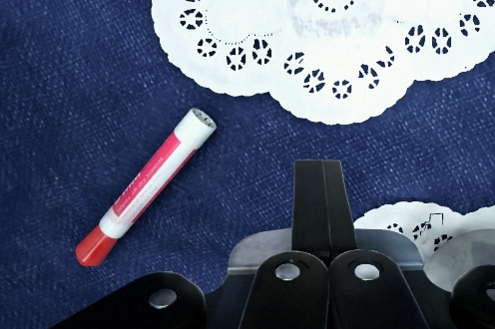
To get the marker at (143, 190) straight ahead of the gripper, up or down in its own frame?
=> To aim directly at the marker at (143, 190), the end effector must shift, in its own frame, down.
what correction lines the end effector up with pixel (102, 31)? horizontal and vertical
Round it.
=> About 5 in to the left and 0 in up.
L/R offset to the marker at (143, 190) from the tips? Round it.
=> About 4 in to the left, I think.
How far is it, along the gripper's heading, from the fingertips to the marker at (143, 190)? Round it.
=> Close to 5 in.
